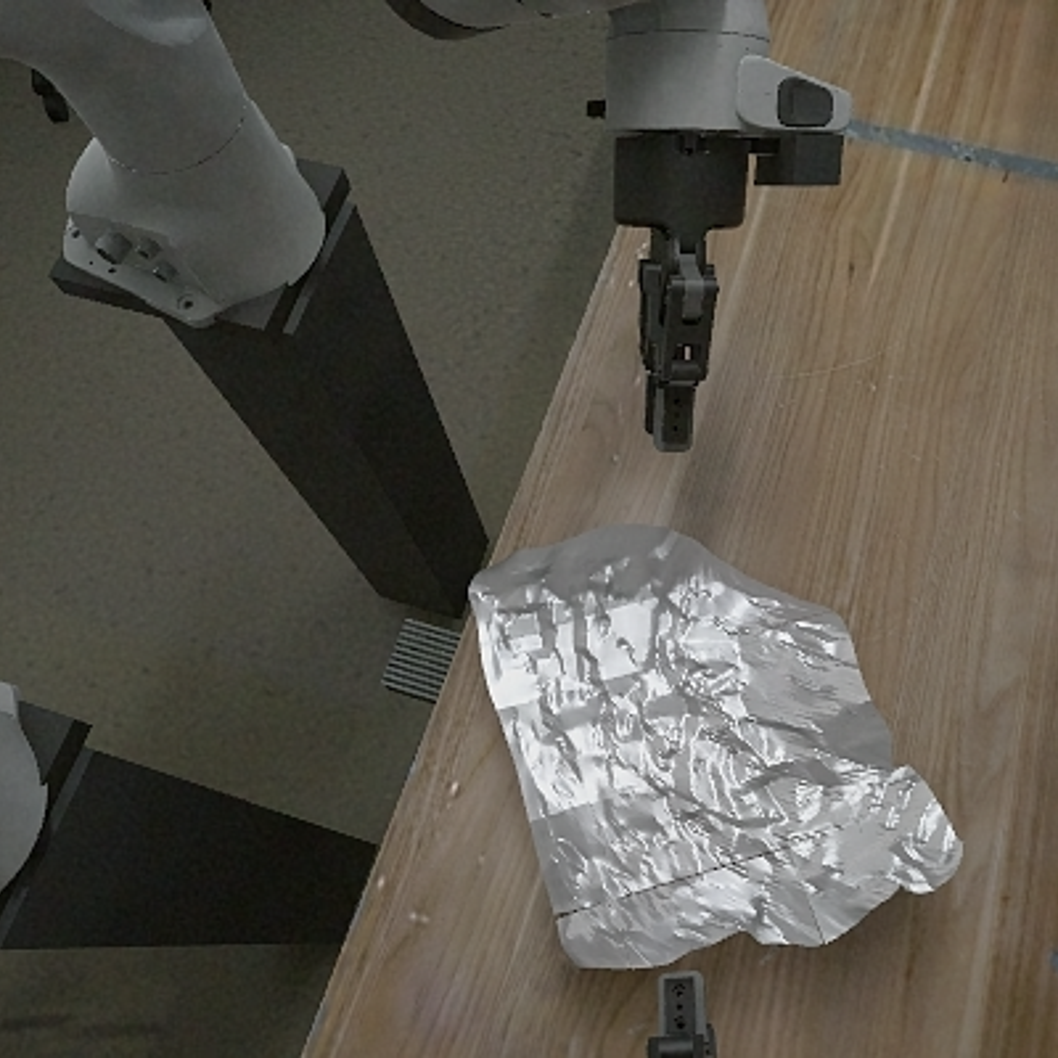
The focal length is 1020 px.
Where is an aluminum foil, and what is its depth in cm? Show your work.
Position in the image: (736, 749)
Edges: (656, 526), (775, 941)
Size in the image = sqrt((775 - 656)^2 + (941 - 526)^2) = 432 px
Actual size ≈ 26.4 cm
Distance from the camera = focal length * actual size / size in the image = 1020 * 26.4 / 432 = 62.3 cm
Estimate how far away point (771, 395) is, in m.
0.803
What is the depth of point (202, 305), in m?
0.835
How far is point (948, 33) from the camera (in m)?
0.928
